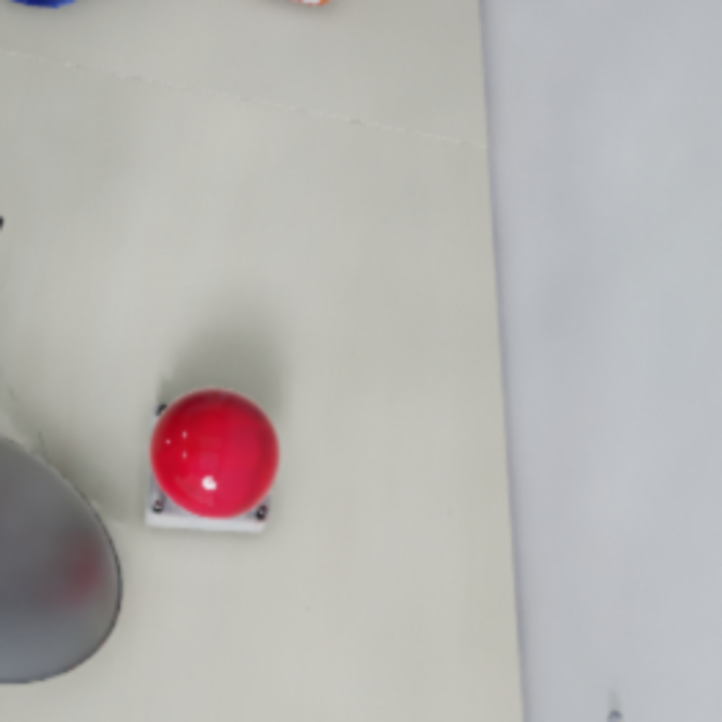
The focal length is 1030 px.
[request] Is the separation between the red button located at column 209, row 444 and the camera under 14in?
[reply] no
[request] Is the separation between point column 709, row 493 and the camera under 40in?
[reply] yes
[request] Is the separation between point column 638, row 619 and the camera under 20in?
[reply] no
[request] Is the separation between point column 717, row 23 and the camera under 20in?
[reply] no
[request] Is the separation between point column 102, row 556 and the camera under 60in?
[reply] yes
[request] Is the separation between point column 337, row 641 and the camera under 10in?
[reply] no
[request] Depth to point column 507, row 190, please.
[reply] Along the camera's viewing axis, point column 507, row 190 is 35.6in out.
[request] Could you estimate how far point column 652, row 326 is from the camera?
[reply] From where the picture was taken, point column 652, row 326 is about 24.8in away.
